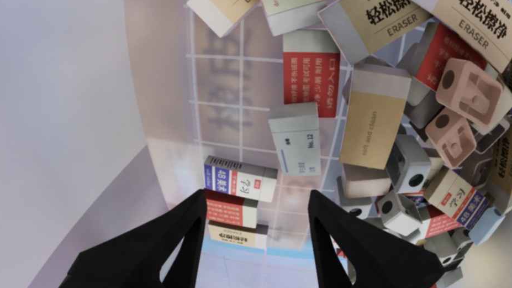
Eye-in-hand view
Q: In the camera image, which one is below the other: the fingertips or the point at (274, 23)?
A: the fingertips
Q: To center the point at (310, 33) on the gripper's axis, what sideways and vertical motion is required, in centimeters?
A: right 2.3, up 8.3
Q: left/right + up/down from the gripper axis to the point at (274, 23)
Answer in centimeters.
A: right 0.7, up 8.7
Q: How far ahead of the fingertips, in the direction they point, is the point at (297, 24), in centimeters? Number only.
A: 0.9
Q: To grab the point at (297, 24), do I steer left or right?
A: right
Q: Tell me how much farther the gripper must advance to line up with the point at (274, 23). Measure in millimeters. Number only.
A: 8
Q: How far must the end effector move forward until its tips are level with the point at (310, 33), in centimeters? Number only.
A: 1.1
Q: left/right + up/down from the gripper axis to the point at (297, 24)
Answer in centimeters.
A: right 1.7, up 8.7
